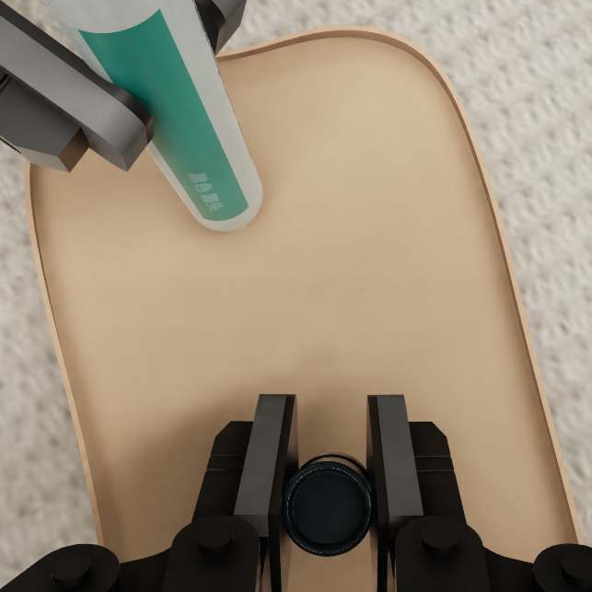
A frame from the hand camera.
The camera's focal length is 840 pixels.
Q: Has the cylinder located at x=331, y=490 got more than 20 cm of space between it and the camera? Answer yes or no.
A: no
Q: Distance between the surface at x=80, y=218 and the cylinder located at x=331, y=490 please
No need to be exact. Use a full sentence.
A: Measured in 3D, the distance from the surface at x=80, y=218 to the cylinder located at x=331, y=490 is 10 cm.
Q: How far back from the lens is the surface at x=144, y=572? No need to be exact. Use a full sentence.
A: From the lens, the surface at x=144, y=572 is about 12 cm away.
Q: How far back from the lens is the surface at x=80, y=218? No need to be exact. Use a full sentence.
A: The surface at x=80, y=218 lies at roughly 19 cm from the camera.
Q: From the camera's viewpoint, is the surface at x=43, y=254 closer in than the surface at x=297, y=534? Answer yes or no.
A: no
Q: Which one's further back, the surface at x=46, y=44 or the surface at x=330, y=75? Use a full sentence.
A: Ranking the surface at x=46, y=44 and the surface at x=330, y=75 by depth, the farther comes out as the surface at x=330, y=75.
